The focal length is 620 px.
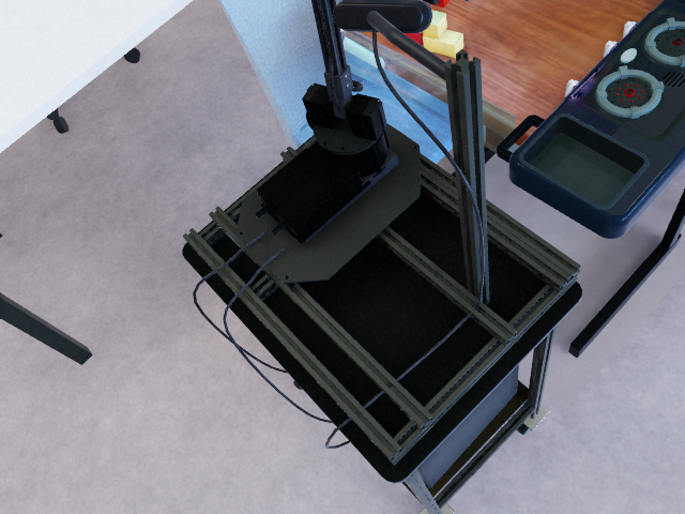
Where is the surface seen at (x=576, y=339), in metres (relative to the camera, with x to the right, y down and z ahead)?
(0.524, 0.186, 1.390)

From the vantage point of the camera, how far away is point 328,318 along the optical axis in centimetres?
82.6

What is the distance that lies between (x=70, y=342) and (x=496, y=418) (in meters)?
1.094

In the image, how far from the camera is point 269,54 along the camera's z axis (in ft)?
3.990

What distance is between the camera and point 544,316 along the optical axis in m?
0.804

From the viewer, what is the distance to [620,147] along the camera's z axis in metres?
0.817

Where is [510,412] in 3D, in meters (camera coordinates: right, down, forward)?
(0.332, 0.309, 1.229)

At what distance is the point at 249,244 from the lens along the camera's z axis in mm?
881

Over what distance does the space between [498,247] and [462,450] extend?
20.49 inches

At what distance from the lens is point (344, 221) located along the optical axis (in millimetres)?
872

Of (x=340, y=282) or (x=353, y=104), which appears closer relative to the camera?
(x=353, y=104)

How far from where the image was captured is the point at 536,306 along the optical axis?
798 mm

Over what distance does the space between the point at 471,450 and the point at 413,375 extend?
0.491 m

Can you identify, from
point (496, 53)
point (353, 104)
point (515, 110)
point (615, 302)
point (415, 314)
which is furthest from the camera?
point (615, 302)

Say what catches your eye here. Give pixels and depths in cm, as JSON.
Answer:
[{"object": "dark blue toy stove", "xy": [571, 165], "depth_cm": 85.6}]

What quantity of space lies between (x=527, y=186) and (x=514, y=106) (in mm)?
159

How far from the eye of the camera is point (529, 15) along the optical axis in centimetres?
102.3

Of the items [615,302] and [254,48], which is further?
[615,302]
